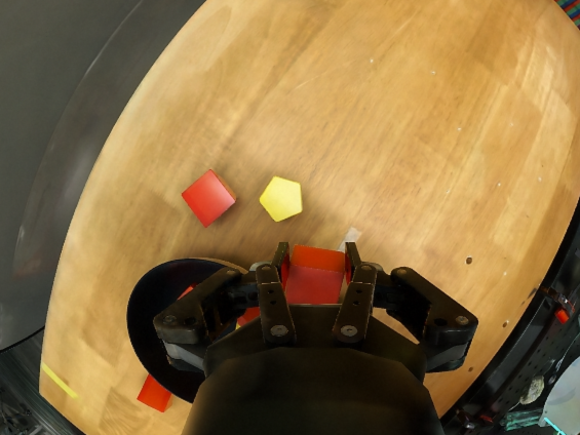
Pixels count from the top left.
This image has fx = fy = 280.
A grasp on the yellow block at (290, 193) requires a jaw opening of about 3.8 cm.
